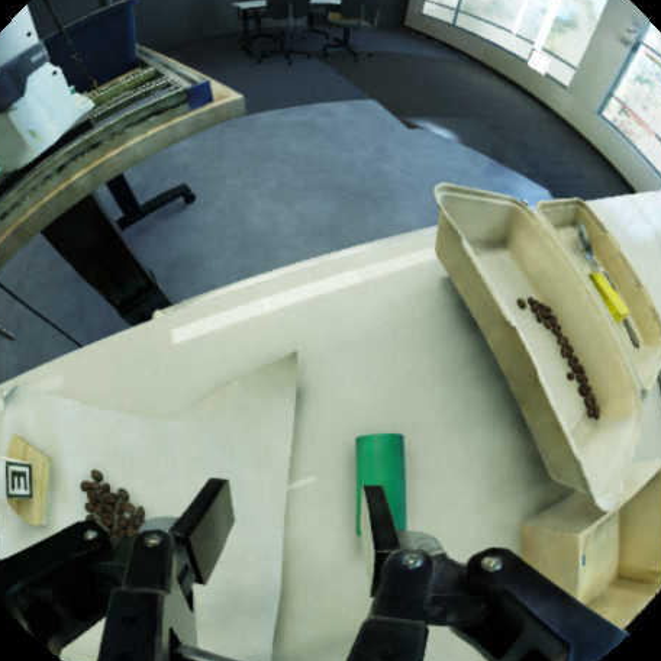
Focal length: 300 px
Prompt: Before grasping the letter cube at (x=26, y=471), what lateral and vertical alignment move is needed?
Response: Shift 22.0 centimetres left and 4.8 centimetres down.

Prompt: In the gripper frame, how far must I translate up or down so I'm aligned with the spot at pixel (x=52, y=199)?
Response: The TCP, moving up or down in the gripper's own frame to center on the spot at pixel (x=52, y=199), needs to go 22.5 centimetres up.

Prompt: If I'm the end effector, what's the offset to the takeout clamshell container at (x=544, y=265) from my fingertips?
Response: 21.3 centimetres right, 12.0 centimetres up and 12.9 centimetres forward from the fingertips.

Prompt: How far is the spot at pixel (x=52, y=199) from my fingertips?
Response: Approximately 44.1 centimetres.

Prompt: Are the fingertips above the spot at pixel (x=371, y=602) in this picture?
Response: Yes.

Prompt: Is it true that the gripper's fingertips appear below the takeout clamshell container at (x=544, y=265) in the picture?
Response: Yes.

